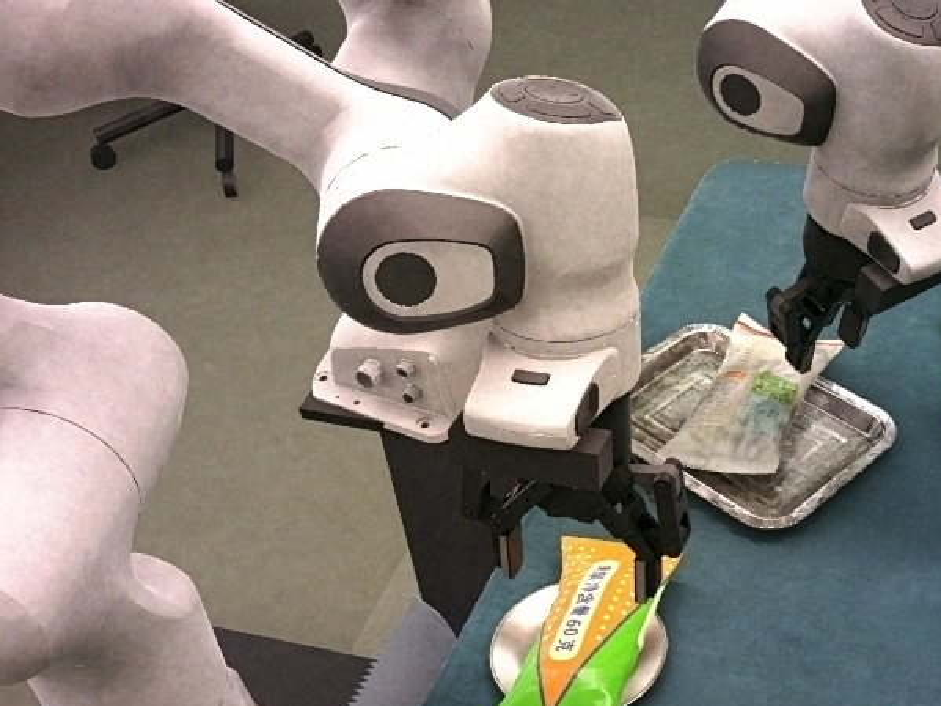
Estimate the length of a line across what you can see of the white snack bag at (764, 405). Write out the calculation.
Actual size: about 8.5 cm
Edges: (713, 379), (793, 421)
Size in pixels = sqrt((793 - 713)^2 + (421 - 379)^2) = 90 px
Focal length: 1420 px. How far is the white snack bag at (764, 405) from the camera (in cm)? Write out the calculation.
Depth = focal length * actual size / size in pixels = 1420 * 8.5 / 90 = 134.1 cm
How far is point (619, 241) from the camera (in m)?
0.780
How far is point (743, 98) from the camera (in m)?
0.968
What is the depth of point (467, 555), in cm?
143.8
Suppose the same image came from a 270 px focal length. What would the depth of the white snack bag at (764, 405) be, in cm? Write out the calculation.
Depth = focal length * actual size / size in pixels = 270 * 8.5 / 90 = 25.5 cm
